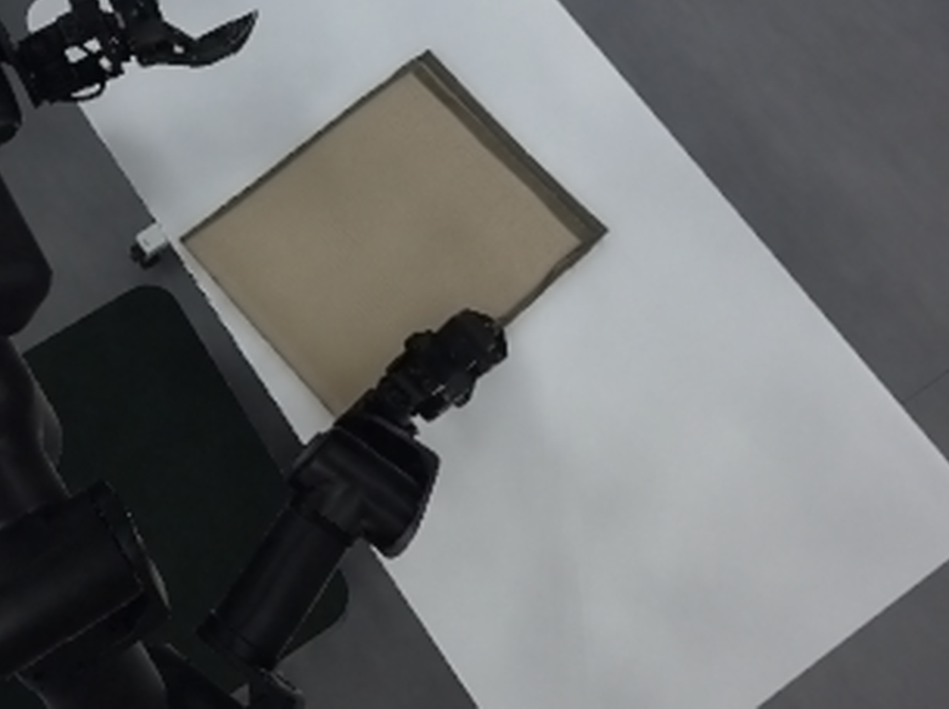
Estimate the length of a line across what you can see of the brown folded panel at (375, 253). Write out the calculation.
True size ~ 39.6 cm
Edge pixels: (271, 344), (511, 137)
Apparent size = sqrt((511 - 271)**2 + (344 - 137)**2) = 317 px
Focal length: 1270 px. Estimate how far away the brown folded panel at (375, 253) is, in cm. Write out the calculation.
Depth = focal length * true size / apparent size = 1270 * 39.6 / 317 = 158.6 cm
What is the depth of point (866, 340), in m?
2.303
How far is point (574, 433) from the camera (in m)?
1.461
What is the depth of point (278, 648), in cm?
117.1
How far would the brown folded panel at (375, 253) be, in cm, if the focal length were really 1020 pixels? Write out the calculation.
Depth = focal length * true size / apparent size = 1020 * 39.6 / 317 = 127.4 cm
